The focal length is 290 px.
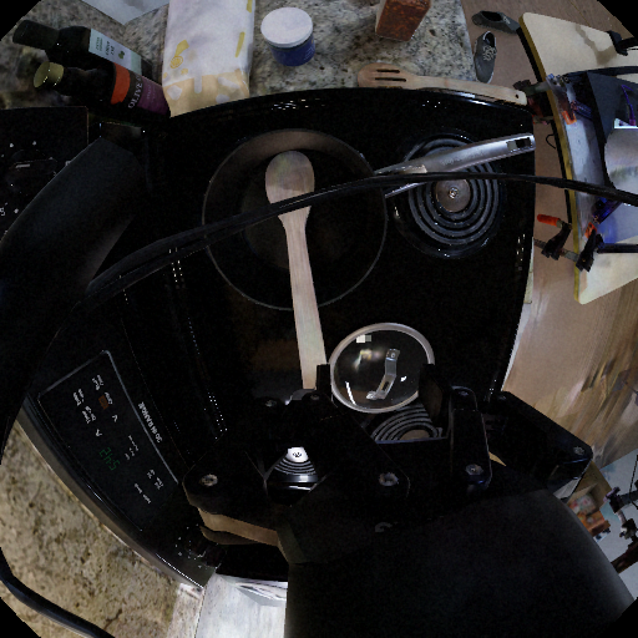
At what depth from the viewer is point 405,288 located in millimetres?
408

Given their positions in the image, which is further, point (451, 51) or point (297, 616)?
point (451, 51)

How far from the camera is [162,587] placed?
13.00 inches

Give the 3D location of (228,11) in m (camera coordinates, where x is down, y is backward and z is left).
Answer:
(-0.435, -0.232, 0.128)

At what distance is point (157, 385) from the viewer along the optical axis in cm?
37.9

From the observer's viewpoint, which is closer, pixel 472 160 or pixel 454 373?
pixel 472 160

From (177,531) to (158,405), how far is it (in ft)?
0.68

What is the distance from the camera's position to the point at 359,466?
73 mm

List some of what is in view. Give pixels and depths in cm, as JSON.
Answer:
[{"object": "glass pot lid", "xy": [378, 364], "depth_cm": 44.0}, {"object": "dark bottle", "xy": [128, 101], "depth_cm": 23.9}, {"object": "blue jar", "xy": [308, 51], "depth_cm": 28.3}, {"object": "wooden spoon", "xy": [304, 283], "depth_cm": 28.5}, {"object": "wooden spatula", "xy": [365, 72], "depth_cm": 31.2}]

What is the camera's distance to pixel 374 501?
0.06m

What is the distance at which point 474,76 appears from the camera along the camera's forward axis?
30.6 cm

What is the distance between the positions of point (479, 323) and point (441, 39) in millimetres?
480

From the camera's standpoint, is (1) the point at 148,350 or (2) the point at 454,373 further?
(2) the point at 454,373

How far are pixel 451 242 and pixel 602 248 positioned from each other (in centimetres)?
44.5

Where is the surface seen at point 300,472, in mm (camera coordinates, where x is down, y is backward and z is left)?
(333, -570, 39)

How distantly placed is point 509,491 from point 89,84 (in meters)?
0.45

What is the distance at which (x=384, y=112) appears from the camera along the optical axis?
30.7 cm

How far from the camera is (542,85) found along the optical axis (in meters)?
0.31
